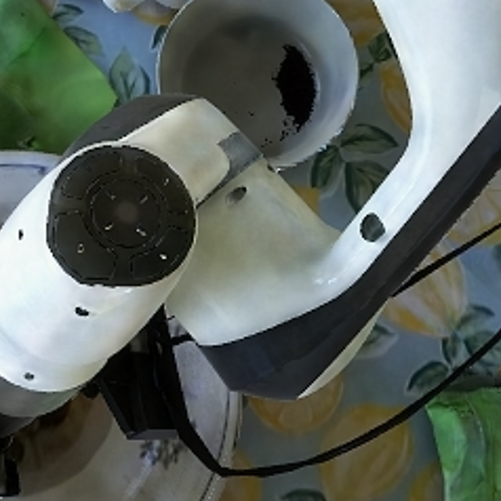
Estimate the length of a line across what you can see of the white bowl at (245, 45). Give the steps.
Real size ≈ 14.5 cm
Edges: (183, 7), (349, 116)
Size in the image = √((349 − 183)² + (116 − 7)²) = 199 px
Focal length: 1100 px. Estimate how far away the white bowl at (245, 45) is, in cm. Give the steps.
Distance from the camera = focal length × real size ÷ size in the image = 1100 × 14.5 ÷ 199 = 80.2 cm
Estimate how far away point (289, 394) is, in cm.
57.4
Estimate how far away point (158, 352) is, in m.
0.658
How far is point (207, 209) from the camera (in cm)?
56.5
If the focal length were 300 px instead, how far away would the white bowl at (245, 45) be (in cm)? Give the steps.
Distance from the camera = focal length × real size ÷ size in the image = 300 × 14.5 ÷ 199 = 21.9 cm
